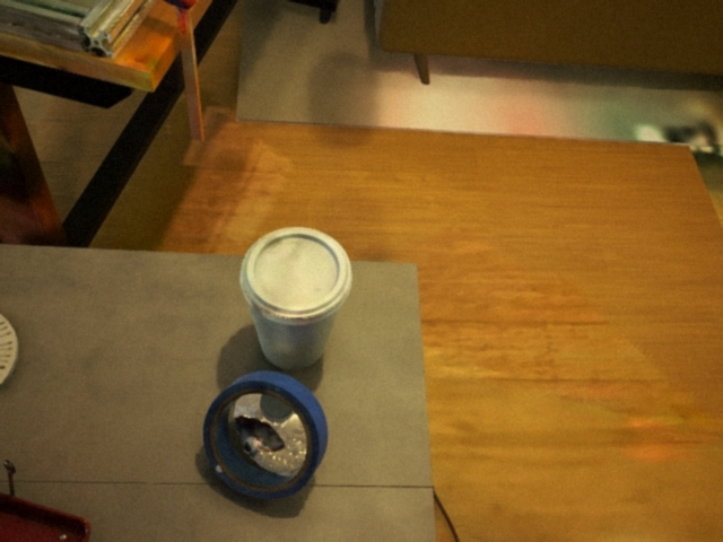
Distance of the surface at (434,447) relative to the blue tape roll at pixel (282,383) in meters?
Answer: 0.92m
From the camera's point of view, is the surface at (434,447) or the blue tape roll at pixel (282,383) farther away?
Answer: the surface at (434,447)
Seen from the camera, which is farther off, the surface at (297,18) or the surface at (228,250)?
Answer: the surface at (297,18)
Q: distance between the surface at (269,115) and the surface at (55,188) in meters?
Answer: 0.54m
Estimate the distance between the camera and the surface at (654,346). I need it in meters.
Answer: 1.59m
